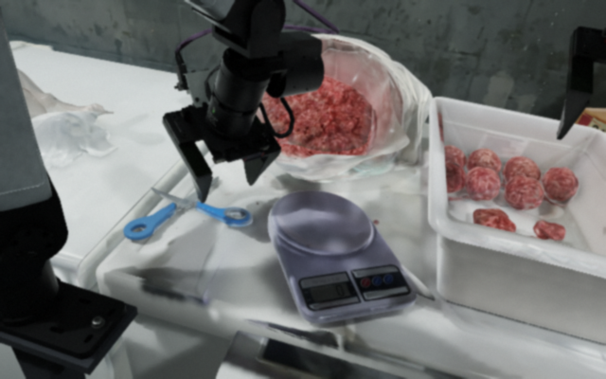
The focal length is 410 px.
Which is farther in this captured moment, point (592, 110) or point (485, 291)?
point (592, 110)

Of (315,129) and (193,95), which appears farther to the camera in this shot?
(315,129)

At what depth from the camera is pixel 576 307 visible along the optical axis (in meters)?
0.476

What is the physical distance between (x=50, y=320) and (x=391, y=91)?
69.5 cm

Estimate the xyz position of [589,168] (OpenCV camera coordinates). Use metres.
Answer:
(0.514, -0.038, 0.734)

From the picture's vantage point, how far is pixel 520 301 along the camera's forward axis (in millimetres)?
496

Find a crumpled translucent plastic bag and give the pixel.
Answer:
(75,140)

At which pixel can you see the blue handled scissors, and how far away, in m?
[150, 223], 0.574 m

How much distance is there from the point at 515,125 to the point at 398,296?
1.534 feet

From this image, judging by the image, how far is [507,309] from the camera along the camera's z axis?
51.1cm

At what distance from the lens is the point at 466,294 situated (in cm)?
51.4

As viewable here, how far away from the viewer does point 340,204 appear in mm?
625

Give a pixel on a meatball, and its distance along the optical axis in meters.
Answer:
[516, 193], 0.712 meters

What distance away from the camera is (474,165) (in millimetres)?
768

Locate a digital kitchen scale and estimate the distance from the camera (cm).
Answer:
(332, 274), 52.0 cm

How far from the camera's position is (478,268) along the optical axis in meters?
0.479

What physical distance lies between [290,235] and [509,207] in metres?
0.436

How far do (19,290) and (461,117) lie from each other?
0.742 metres

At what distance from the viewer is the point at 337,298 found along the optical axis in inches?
19.28

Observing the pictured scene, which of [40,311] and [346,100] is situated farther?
[346,100]

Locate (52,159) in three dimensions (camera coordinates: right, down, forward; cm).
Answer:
(-45.8, -5.5, 74.8)
